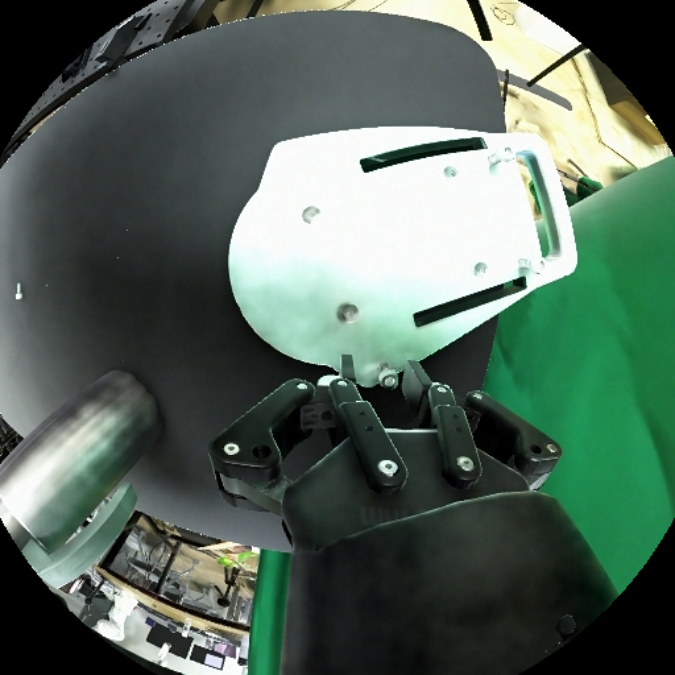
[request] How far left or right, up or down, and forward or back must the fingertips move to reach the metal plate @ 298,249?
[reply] The fingertips need to go 51 mm to the left, 75 mm up and 21 mm forward.
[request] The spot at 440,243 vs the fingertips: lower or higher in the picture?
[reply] The spot at 440,243 is higher in the picture.
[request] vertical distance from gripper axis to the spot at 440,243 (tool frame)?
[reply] Target offset 83 mm up.
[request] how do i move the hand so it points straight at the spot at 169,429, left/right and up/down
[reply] Slide 214 mm to the left and 101 mm down.
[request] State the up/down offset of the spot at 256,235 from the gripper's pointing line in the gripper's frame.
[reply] 87 mm up in the wrist view.
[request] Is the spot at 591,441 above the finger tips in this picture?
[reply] No.
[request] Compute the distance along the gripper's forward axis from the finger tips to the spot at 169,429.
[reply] About 43 mm.
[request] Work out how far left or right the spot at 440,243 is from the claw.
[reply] For the spot at 440,243: 44 mm to the right.
